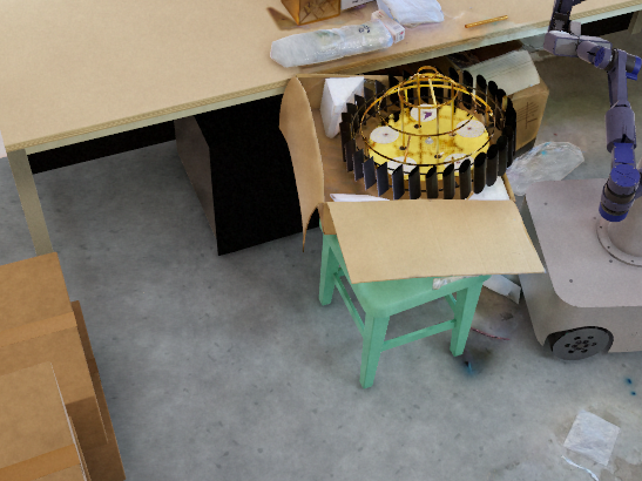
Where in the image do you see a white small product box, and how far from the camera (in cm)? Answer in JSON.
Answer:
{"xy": [399, 29], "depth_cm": 284.7}

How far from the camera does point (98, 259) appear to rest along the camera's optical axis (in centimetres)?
330.6

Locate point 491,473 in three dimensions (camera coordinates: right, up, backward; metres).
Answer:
(0.520, -0.712, -2.842)

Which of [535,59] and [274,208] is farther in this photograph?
[535,59]

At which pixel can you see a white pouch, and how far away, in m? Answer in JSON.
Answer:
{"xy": [419, 1], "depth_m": 2.935}

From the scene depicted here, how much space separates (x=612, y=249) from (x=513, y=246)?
772 mm

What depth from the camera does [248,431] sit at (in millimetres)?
2900

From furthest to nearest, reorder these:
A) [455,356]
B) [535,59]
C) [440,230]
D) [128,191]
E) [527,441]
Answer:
[535,59] → [128,191] → [455,356] → [527,441] → [440,230]

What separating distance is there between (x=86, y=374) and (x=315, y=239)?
1.21 metres

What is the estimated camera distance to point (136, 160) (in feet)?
11.91

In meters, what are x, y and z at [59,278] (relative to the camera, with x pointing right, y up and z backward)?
(-0.727, -0.106, -2.600)

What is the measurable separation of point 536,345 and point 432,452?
1.839 ft

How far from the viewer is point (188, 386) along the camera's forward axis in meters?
2.99

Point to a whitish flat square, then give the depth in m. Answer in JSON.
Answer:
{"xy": [583, 434], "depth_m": 2.937}

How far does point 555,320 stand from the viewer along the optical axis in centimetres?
297.1

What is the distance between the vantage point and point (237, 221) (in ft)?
10.66

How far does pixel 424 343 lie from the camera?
313.8cm

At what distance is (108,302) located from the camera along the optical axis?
3.19 metres

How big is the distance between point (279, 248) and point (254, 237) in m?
0.10

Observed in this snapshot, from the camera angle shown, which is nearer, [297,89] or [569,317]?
[297,89]
